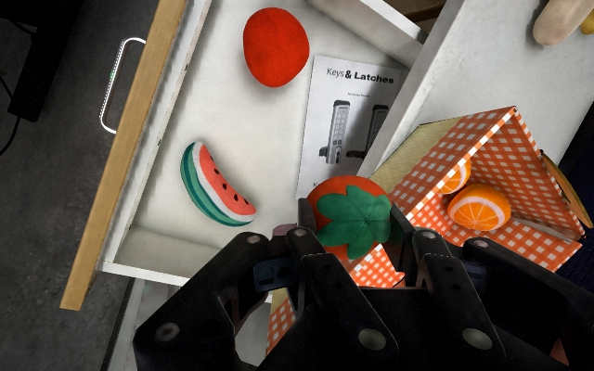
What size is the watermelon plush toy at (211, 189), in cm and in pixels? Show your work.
Actual size: about 12.0 cm
Edge pixels: (183, 154), (240, 226)
Apparent size = sqrt((240 - 183)^2 + (226 - 154)^2) = 92 px
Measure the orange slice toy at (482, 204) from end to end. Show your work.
Actual size: about 4.9 cm
Edge pixels: (471, 228), (491, 187)
Apparent size = sqrt((491 - 471)^2 + (228 - 187)^2) = 46 px
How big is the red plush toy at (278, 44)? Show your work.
Actual size: about 7.2 cm
Edge pixels: (245, 56), (307, 35)
Apparent size = sqrt((307 - 245)^2 + (56 - 35)^2) = 65 px
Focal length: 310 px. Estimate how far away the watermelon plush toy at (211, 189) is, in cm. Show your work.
Depth = focal length * actual size / apparent size = 310 * 12.0 / 92 = 40.4 cm
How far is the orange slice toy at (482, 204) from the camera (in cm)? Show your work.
Depth = focal length * actual size / apparent size = 310 * 4.9 / 46 = 33.0 cm
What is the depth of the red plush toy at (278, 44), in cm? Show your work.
Depth = focal length * actual size / apparent size = 310 * 7.2 / 65 = 34.3 cm
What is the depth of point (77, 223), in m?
1.085
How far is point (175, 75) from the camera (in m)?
0.296
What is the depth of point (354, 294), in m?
0.083
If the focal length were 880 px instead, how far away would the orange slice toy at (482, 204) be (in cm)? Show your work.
Depth = focal length * actual size / apparent size = 880 * 4.9 / 46 = 93.7 cm
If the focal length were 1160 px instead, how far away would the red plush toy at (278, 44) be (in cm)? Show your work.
Depth = focal length * actual size / apparent size = 1160 * 7.2 / 65 = 128.5 cm
